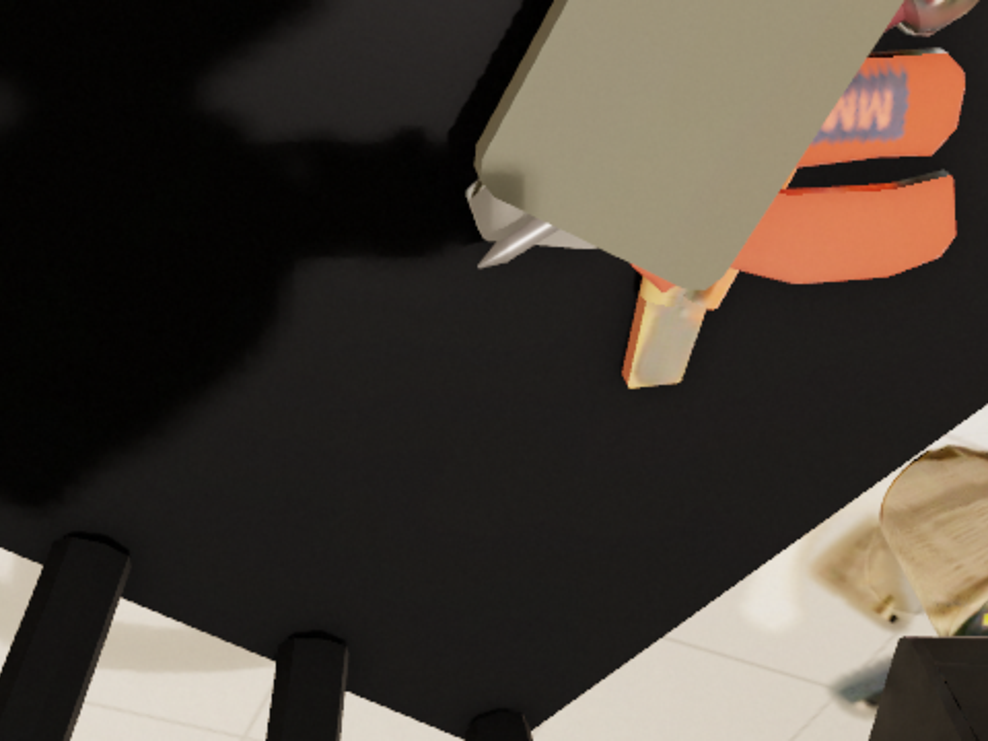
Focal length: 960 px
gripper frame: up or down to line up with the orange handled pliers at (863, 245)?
down
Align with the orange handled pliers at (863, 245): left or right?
right
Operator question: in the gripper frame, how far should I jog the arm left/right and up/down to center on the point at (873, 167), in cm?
15.2 cm to the right / 4.5 cm down
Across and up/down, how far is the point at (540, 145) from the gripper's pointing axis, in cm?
3.3 cm to the right / 1.7 cm down
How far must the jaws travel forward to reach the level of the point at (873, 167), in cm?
25.7 cm
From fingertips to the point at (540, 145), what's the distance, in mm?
194 mm
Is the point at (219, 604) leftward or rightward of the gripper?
left
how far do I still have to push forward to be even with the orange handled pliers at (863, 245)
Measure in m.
0.233 m
